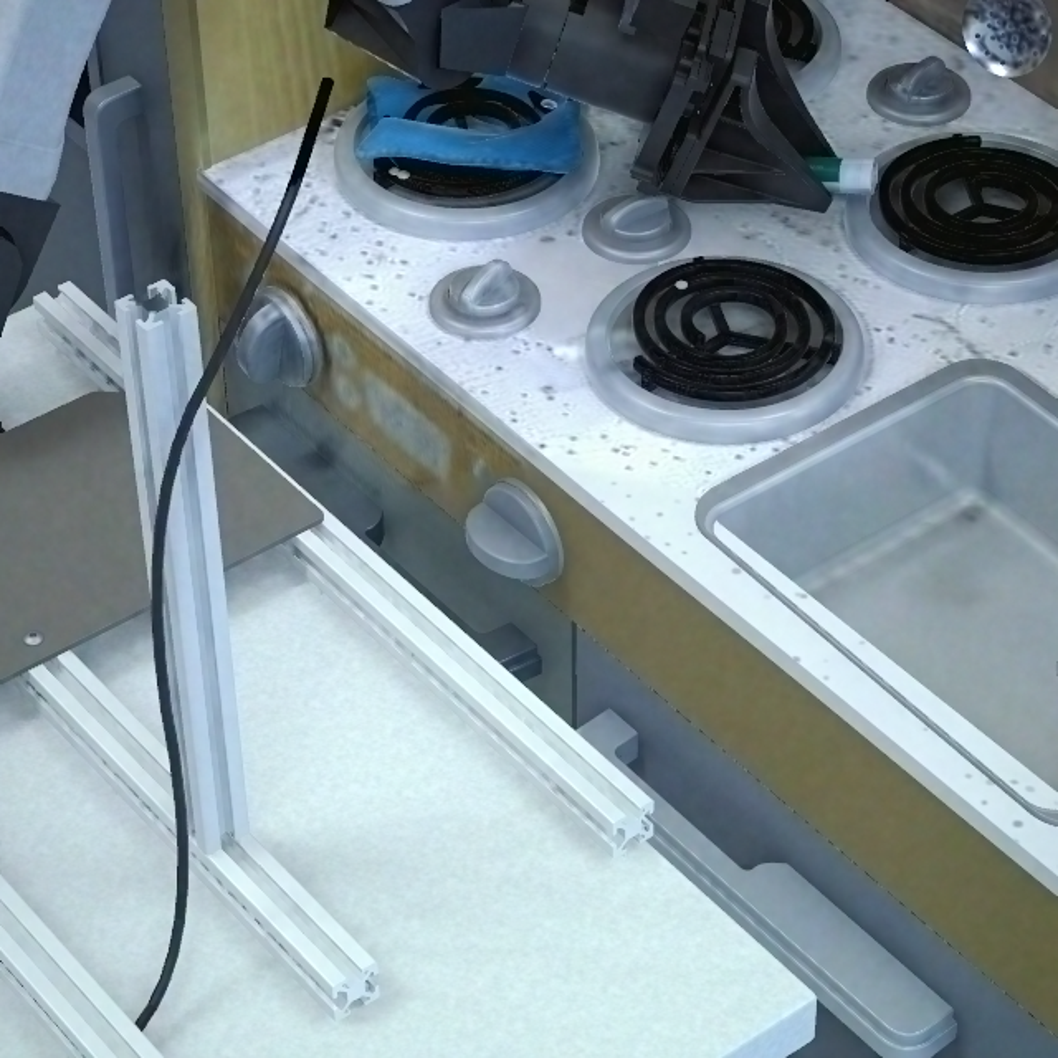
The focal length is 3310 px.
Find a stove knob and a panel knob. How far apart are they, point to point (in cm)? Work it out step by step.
Stove knob: at (923, 86), depth ≈ 172.1 cm
Panel knob: at (268, 323), depth ≈ 166.5 cm
Offset across the image ≈ 35.9 cm
Depth offset = 172.1 − 166.5 = 5.6 cm
Straight-line distance = √(offset across the image² + depth offset²) = √(35.9² + 5.6²) = 36.3 cm
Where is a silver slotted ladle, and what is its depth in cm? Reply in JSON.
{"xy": [986, 7], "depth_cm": 166.6}
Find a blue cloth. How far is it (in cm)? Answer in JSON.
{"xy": [559, 151], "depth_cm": 165.7}
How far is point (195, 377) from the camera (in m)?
1.103
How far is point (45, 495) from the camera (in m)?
1.396
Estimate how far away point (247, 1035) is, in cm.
120.3
